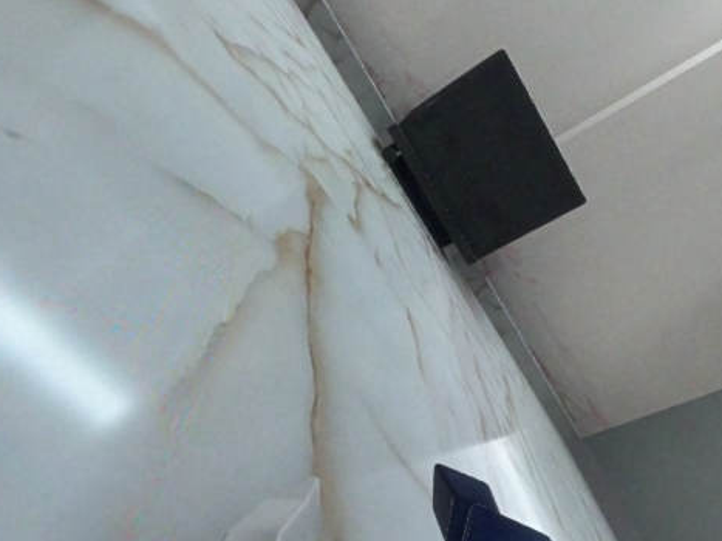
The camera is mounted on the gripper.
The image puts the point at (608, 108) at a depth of 1243mm.
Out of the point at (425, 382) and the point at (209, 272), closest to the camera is the point at (209, 272).
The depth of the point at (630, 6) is 1102mm.
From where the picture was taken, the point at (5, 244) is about 85mm away.
